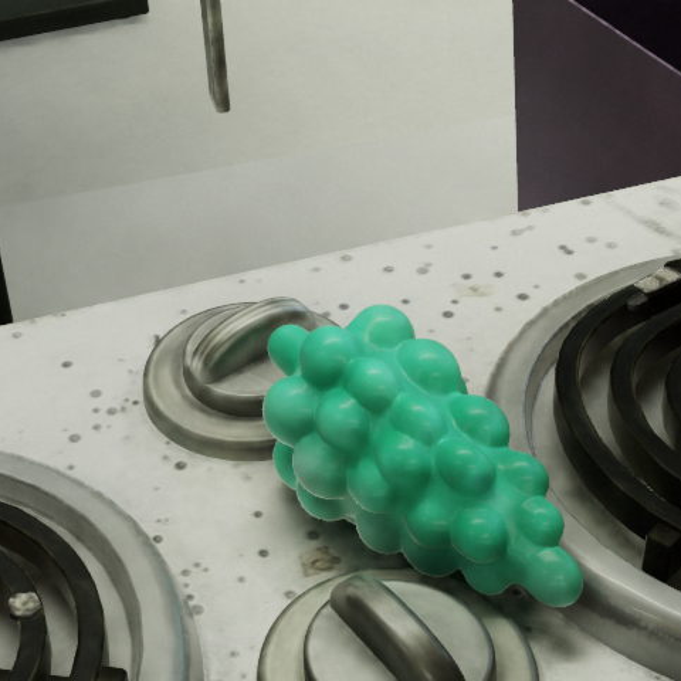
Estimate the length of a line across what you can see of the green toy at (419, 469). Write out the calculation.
Real size ~ 3.8 cm
Opposite edges: (356, 525), (495, 404)
Size in the image = sqrt((495 - 356)**2 + (525 - 404)**2) = 184 px
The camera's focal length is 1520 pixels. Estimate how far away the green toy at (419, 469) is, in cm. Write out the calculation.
Distance = focal length * real size / size in the image = 1520 * 3.8 / 184 = 31.4 cm
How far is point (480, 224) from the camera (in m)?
0.41
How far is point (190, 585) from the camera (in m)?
0.32
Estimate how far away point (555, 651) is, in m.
0.29
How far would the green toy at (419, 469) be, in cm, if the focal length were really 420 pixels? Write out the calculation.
Distance = focal length * real size / size in the image = 420 * 3.8 / 184 = 8.7 cm
